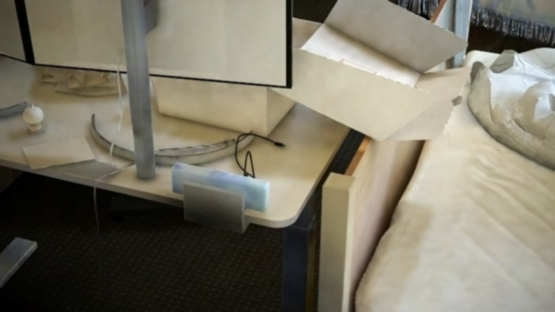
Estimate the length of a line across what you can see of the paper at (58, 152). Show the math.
Physical span ≈ 14.7 cm
Opposite edges: (26, 158), (90, 147)
Span in pixels = √((90 − 26)² + (158 − 147)²) = 65 px
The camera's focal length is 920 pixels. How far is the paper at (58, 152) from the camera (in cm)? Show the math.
Depth = focal length × physical span / span in pixels = 920 × 14.7 / 65 = 208.1 cm
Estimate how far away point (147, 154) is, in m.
2.05
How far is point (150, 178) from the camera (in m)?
2.08
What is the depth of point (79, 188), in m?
3.69
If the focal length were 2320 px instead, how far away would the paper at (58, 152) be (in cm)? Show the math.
Depth = focal length × physical span / span in pixels = 2320 × 14.7 / 65 = 524.7 cm
